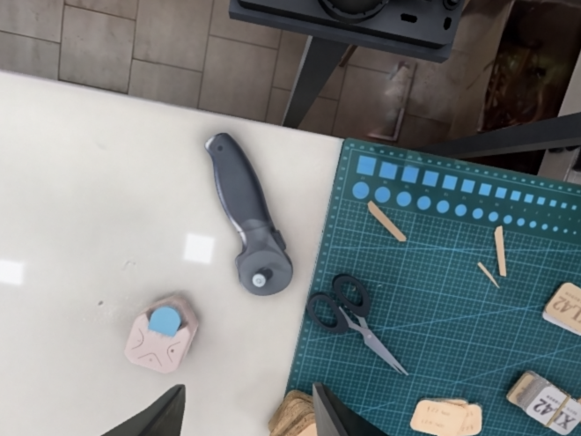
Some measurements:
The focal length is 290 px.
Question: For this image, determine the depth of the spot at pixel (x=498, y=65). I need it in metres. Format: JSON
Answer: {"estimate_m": 1.338}

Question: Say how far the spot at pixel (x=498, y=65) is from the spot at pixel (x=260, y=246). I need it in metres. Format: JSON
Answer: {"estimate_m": 1.529}

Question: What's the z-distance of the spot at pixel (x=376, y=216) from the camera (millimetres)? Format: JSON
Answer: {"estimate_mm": 309}

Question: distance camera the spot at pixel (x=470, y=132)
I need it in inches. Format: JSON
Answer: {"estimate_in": 55.1}

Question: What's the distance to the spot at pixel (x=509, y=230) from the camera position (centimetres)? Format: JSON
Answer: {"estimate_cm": 32.8}

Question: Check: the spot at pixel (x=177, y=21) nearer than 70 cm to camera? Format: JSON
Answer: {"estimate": false}

